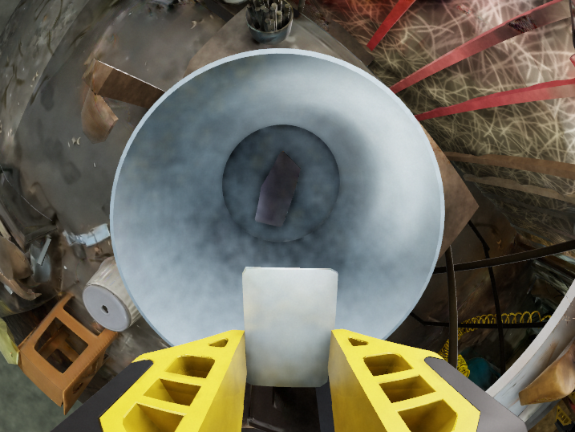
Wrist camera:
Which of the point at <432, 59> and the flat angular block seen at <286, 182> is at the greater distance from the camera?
point at <432, 59>

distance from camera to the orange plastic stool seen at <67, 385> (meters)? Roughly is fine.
0.53

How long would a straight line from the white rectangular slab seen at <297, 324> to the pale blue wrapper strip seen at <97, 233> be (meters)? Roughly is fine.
1.01

